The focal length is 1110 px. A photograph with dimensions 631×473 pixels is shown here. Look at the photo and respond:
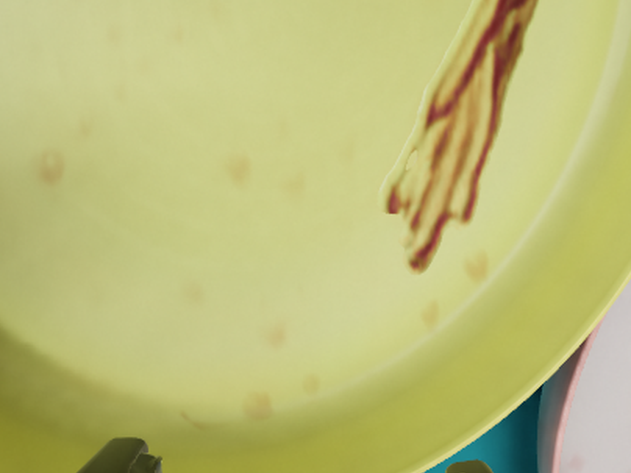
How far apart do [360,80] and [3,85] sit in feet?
0.214

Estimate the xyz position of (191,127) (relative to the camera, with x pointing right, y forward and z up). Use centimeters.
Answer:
(-2.1, 18.9, 1.9)

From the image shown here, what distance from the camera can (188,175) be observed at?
0.628ft

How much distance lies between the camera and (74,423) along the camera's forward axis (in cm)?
19.2

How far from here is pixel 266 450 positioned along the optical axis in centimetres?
21.1

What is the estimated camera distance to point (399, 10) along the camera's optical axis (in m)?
0.204

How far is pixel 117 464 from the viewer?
0.089 meters

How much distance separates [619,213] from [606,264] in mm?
11

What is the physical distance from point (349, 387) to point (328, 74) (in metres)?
0.064

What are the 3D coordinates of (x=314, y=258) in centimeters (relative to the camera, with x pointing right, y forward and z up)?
(0.0, 21.0, -0.4)

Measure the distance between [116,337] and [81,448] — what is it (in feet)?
0.066

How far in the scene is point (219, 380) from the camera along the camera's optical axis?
20.7 centimetres

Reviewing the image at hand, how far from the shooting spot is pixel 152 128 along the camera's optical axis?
18.5 cm

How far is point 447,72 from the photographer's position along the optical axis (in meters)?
0.213

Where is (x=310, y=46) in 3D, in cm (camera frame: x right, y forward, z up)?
(-0.1, 19.6, 3.3)

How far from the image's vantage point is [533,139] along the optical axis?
23.0cm
